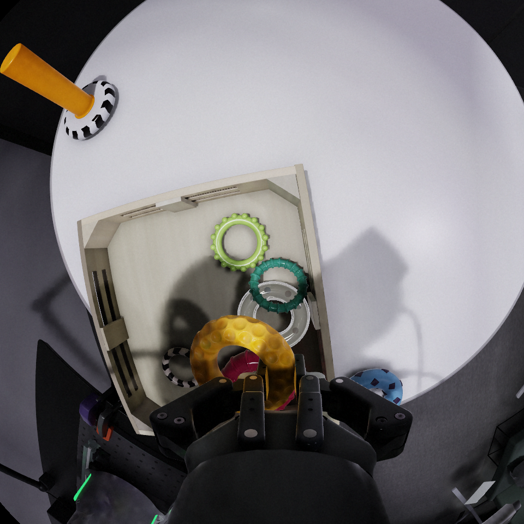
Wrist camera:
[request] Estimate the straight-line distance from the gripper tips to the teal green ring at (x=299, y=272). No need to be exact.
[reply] 12 cm
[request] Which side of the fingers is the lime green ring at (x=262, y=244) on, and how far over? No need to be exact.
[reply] left 2 cm
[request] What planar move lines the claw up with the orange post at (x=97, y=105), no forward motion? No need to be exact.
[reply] left 28 cm, then up 31 cm
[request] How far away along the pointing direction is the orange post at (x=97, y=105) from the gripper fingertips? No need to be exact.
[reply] 9 cm
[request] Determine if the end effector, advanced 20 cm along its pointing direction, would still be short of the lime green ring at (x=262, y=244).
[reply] no
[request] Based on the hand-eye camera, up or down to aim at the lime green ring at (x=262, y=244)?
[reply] up
